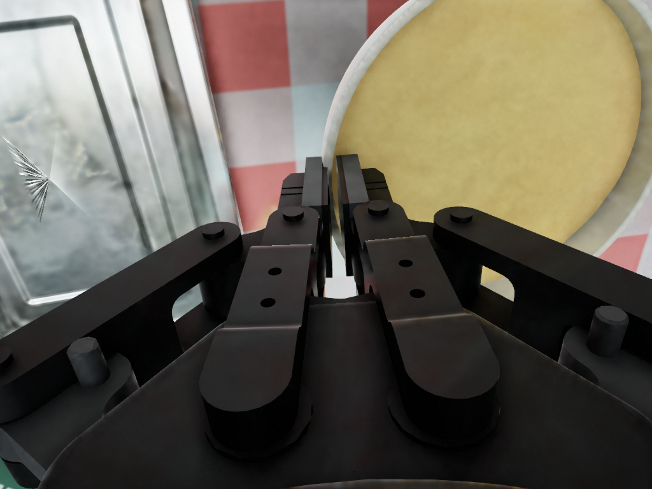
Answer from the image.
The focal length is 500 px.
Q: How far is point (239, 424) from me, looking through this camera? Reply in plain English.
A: Roughly 6.0 centimeters from the viewpoint.
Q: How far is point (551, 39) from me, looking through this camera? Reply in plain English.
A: Roughly 14.8 centimeters from the viewpoint.
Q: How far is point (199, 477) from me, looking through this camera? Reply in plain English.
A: Roughly 6.1 centimeters from the viewpoint.
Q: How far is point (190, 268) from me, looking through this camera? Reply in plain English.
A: Roughly 10.1 centimeters from the viewpoint.
